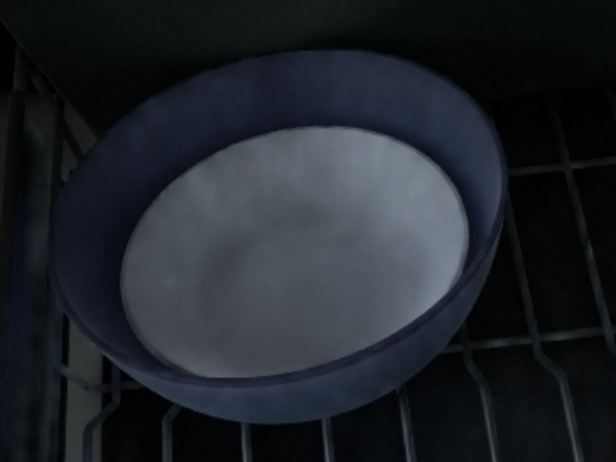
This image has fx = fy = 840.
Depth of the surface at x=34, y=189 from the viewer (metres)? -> Roughly 0.362 m.
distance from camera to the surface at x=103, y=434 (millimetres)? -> Approximately 373 mm.
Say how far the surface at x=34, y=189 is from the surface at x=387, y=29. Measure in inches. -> Close to 6.4 in.
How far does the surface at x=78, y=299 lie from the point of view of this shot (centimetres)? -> Depth: 30.9 cm.
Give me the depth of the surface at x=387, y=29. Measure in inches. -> It's roughly 14.3 in from the lens.
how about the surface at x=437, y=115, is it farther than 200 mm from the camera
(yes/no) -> Yes.
